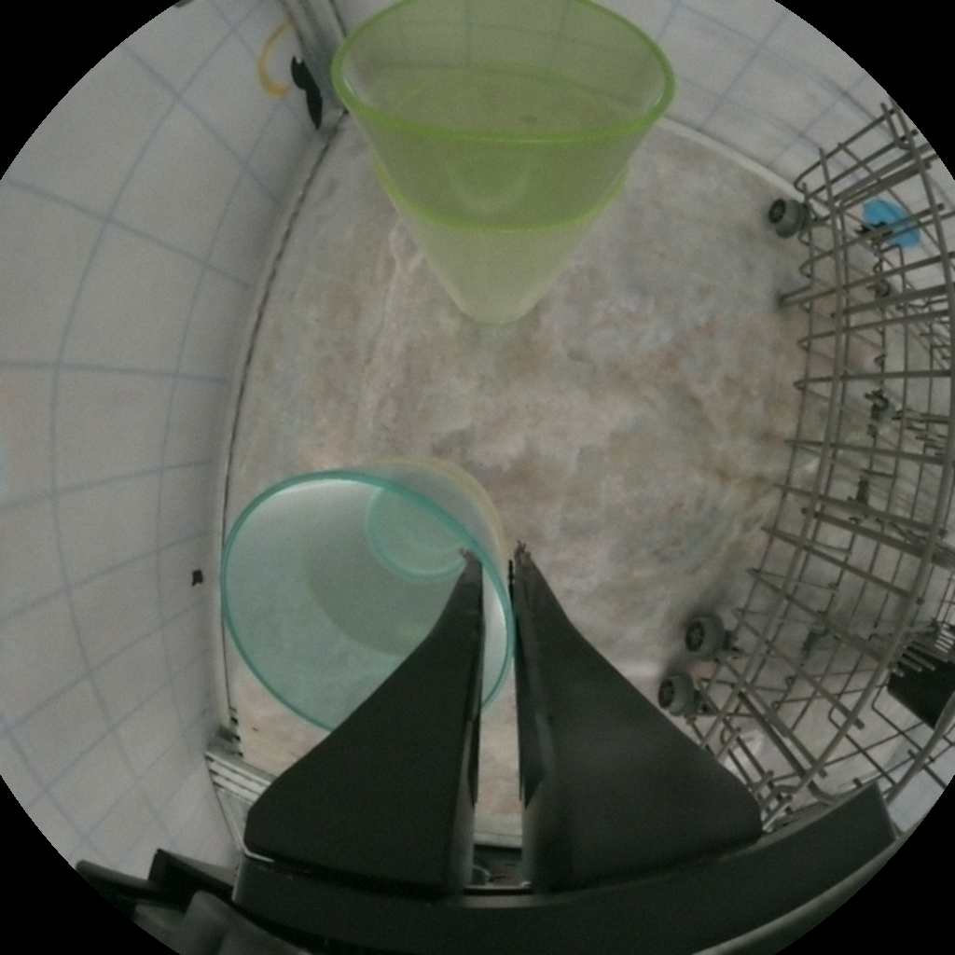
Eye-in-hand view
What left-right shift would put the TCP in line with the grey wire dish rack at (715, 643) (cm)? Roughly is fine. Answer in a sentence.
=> The lateral shift required before the jaws line up with the grey wire dish rack at (715, 643) is 16 centimetres to the right.
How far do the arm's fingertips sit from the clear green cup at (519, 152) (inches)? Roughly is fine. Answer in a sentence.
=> The separation between the fingertips and the clear green cup at (519, 152) measures 4 inches.
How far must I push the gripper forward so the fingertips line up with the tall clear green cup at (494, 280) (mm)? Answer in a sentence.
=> The remaining forward travel before the fingers are even with the tall clear green cup at (494, 280) is 80 millimetres.
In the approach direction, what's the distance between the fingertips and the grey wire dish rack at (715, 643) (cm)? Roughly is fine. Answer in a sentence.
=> To be level with the grey wire dish rack at (715, 643), the gripper must still advance 6 centimetres.
